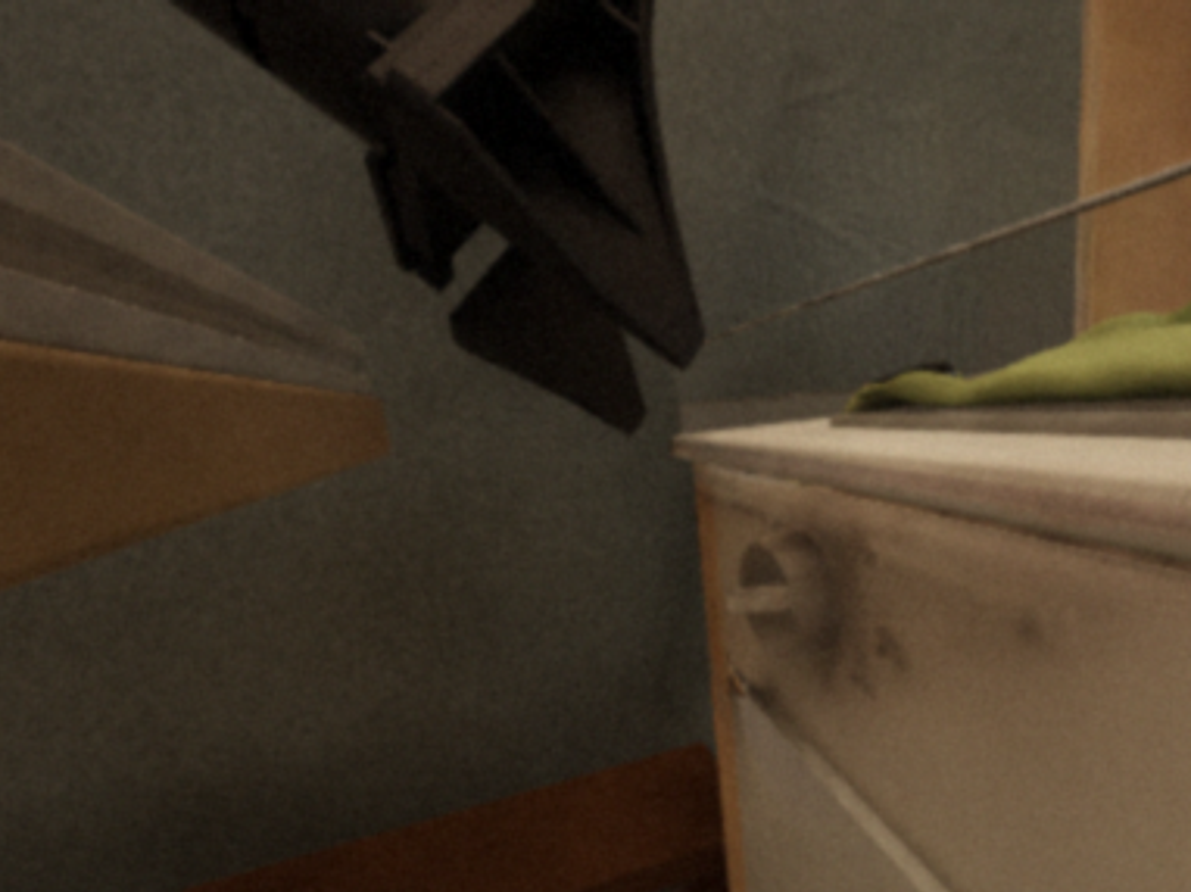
Measure the width of the oven knob at (805, 612) from the image.
Answer: 26 millimeters.
If I'm looking through this camera, how far away is the oven knob at (805, 612)?
Answer: 136 millimeters.
